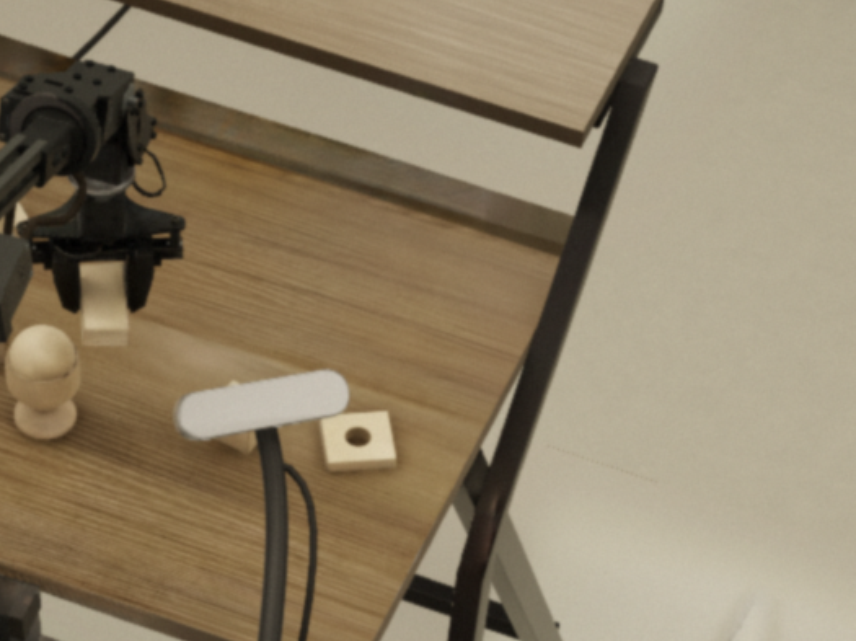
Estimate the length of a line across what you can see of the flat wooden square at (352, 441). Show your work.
True size: about 4.7 cm
Opposite edges: (322, 445), (392, 438)
Size in pixels = sqrt((392 - 322)^2 + (445 - 438)^2) = 70 px
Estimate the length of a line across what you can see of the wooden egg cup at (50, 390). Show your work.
True size: about 4.3 cm
Opposite edges: (9, 390), (76, 390)
Size in pixels = 76 - 9 = 67 px
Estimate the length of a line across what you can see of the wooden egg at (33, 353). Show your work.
True size: about 4.1 cm
Opposite edges: (9, 353), (74, 353)
Size in pixels = 74 - 9 = 65 px
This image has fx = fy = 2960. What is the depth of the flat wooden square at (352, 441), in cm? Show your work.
Depth = focal length * true size / size in pixels = 2960 * 4.7 / 70 = 198.7 cm
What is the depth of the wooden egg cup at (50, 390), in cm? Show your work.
Depth = focal length * true size / size in pixels = 2960 * 4.3 / 67 = 190.0 cm
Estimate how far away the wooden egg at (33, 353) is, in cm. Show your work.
Depth = focal length * true size / size in pixels = 2960 * 4.1 / 65 = 186.7 cm
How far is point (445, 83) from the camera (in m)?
2.014
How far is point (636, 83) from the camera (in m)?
2.057
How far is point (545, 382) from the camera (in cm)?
205.6
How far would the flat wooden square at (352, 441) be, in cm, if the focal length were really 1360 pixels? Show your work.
Depth = focal length * true size / size in pixels = 1360 * 4.7 / 70 = 91.3 cm
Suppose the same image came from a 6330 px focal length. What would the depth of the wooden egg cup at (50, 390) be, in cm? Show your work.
Depth = focal length * true size / size in pixels = 6330 * 4.3 / 67 = 406.3 cm
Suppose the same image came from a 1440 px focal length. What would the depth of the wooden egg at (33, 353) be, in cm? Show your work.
Depth = focal length * true size / size in pixels = 1440 * 4.1 / 65 = 90.8 cm
